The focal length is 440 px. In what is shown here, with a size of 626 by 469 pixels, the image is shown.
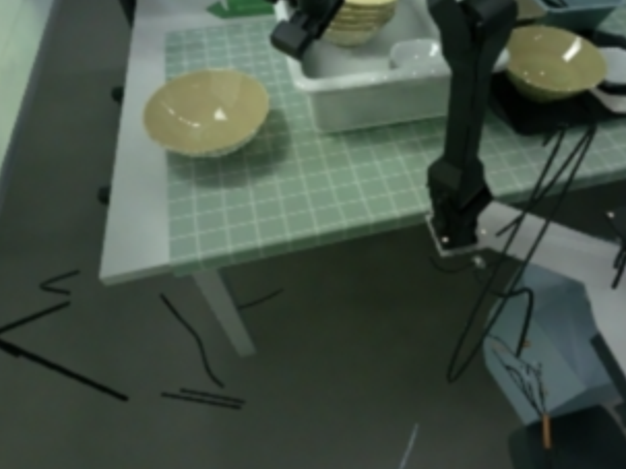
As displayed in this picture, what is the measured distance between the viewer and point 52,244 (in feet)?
5.505

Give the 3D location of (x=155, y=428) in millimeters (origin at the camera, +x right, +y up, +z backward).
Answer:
(-419, -526, -1328)

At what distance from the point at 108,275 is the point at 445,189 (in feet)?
1.733

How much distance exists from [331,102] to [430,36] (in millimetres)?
413

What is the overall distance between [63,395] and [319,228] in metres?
1.070

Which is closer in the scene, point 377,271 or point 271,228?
point 271,228

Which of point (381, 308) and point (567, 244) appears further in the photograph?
point (381, 308)

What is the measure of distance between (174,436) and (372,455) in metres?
0.544

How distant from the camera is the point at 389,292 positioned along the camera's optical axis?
1.489 metres

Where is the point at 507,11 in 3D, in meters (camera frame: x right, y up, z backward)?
(0.206, 0.235, -0.427)

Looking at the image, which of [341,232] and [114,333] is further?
[114,333]

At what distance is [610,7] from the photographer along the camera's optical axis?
0.914 metres

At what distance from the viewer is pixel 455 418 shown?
127.2 cm

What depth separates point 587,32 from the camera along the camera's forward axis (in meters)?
0.989

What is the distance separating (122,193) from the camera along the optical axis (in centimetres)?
81.3

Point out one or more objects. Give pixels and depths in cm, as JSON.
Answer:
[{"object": "yellow bowl", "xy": [189, 122], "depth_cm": 86.7}]

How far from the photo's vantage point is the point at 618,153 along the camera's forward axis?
0.795 m

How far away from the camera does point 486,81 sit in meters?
0.497
